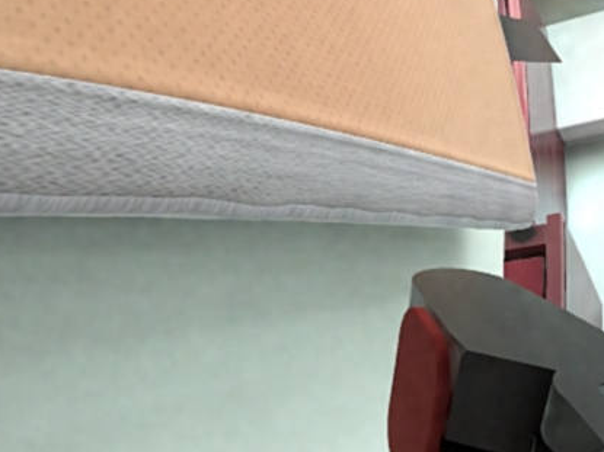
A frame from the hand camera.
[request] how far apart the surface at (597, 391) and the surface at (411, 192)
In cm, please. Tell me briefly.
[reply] approx 23.9 cm
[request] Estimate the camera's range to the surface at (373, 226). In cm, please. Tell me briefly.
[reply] Somewhere near 44.2 cm.
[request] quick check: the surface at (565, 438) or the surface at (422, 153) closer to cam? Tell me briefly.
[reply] Going with the surface at (565, 438).
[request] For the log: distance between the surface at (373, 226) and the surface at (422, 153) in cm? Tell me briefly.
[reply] Close to 10.0 cm.
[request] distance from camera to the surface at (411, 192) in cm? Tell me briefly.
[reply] About 34.1 cm.
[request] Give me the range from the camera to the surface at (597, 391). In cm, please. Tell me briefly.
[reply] 10.6 cm or so.
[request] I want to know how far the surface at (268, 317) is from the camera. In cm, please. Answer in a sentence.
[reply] I'd estimate 34.3 cm.
